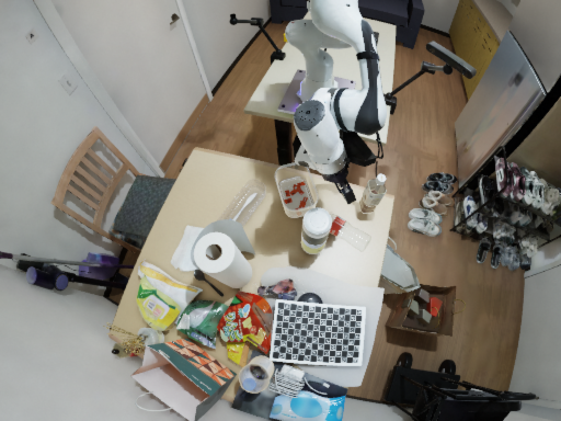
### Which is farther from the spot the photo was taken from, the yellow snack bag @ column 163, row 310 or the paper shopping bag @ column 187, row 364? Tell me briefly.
It's the yellow snack bag.

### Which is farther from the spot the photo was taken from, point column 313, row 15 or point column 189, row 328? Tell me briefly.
It's point column 189, row 328.

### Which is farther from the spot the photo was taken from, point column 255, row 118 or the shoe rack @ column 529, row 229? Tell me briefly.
It's point column 255, row 118.

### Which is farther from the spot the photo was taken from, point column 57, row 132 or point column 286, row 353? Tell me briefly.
It's point column 57, row 132.

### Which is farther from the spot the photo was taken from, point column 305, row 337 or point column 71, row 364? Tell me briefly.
It's point column 305, row 337.

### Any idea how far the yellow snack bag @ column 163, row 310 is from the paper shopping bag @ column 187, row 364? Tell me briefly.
~269mm

